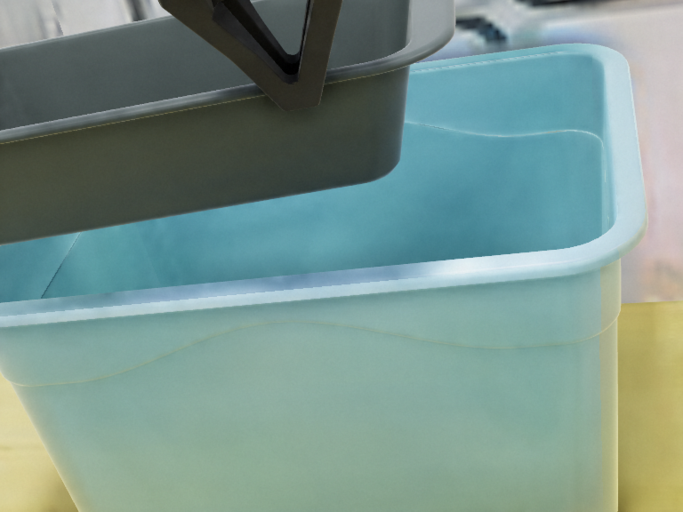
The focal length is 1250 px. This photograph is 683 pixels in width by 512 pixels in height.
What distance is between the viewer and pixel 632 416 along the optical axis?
0.66 m

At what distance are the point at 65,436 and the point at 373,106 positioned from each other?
22.9 cm

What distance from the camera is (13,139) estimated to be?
19.29 inches

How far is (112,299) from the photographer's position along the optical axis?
0.53 meters

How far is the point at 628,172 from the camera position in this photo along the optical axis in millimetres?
534

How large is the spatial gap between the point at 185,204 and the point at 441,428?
0.15 metres

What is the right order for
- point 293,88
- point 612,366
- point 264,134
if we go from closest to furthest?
1. point 293,88
2. point 264,134
3. point 612,366

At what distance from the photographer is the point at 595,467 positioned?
0.56 metres

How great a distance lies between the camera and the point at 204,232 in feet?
2.44

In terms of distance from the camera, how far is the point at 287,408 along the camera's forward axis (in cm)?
56.2

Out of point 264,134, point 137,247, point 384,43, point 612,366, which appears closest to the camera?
point 264,134

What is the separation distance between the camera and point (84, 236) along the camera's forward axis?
693 mm

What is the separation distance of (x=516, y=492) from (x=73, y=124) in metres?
0.26

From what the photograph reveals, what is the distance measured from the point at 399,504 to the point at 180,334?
5.29 inches

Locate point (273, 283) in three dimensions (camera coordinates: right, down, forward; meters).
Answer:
(-0.028, 0.011, 0.516)

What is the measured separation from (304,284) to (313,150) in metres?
0.06

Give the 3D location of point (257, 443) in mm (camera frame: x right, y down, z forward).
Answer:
(-39, 87, 577)

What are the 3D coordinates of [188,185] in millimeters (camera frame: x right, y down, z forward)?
(-63, -29, 515)

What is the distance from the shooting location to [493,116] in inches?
26.77

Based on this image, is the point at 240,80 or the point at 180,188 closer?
the point at 180,188

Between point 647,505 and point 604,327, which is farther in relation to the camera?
point 647,505

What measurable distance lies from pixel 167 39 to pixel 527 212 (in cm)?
23.3
